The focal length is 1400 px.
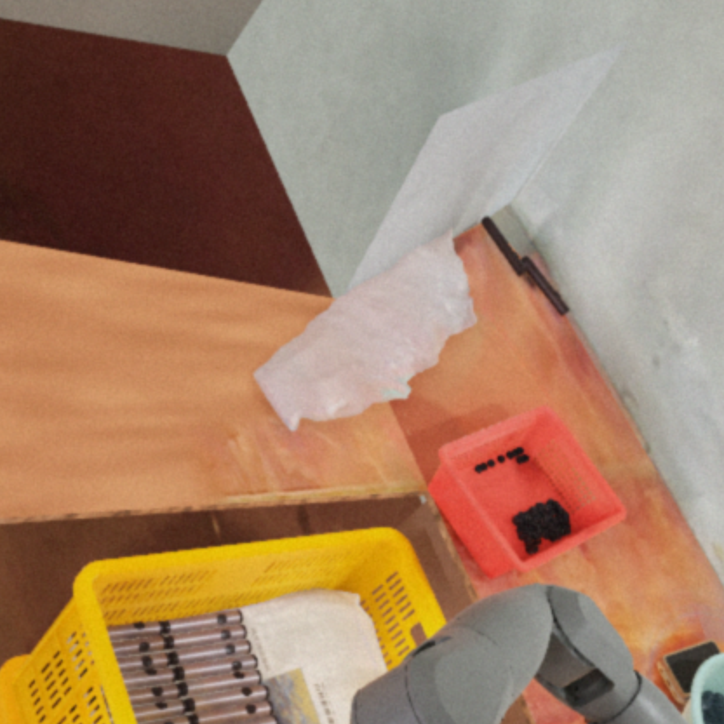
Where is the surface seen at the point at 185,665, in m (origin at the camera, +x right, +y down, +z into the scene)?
(-0.265, 0.456, 2.113)

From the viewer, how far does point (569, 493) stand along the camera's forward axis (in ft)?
8.073

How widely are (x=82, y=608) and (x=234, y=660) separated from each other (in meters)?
0.336

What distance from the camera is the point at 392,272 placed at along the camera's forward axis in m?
2.581

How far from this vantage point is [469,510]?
7.391 feet

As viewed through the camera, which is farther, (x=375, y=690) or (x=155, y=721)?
(x=155, y=721)

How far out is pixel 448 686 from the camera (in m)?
1.409

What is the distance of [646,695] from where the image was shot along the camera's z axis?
181.2 centimetres

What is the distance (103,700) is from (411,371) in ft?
2.623

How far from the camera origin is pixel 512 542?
2.356 meters

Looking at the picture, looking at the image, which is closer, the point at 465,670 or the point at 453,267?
the point at 465,670

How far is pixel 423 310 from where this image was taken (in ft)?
8.301

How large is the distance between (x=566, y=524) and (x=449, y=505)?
0.255 meters

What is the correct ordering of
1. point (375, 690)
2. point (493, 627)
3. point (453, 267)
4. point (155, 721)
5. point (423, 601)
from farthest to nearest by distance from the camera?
point (453, 267)
point (423, 601)
point (155, 721)
point (493, 627)
point (375, 690)

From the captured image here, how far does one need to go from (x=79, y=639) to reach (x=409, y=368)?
2.488ft

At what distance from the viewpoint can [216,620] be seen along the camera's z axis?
2.191 m

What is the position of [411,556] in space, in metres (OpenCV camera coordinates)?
(0.080, 0.316, 2.297)
